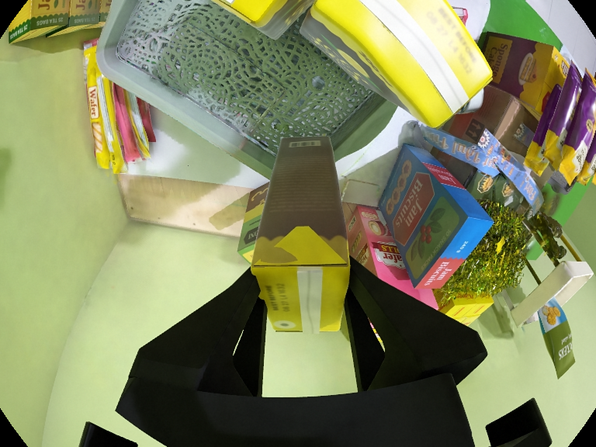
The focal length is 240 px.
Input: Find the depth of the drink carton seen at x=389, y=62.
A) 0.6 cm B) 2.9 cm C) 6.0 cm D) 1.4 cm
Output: C) 6.0 cm
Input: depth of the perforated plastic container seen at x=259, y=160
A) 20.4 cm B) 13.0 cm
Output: A) 20.4 cm
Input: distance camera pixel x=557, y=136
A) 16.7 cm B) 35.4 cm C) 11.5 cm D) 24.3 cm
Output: A) 16.7 cm
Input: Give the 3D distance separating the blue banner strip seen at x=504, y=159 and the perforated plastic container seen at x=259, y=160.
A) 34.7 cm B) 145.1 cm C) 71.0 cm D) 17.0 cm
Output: A) 34.7 cm
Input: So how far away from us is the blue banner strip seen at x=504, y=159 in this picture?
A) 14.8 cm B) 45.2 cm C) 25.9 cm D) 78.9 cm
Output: C) 25.9 cm
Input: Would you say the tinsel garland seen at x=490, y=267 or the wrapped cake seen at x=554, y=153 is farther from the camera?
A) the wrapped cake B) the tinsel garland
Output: B) the tinsel garland
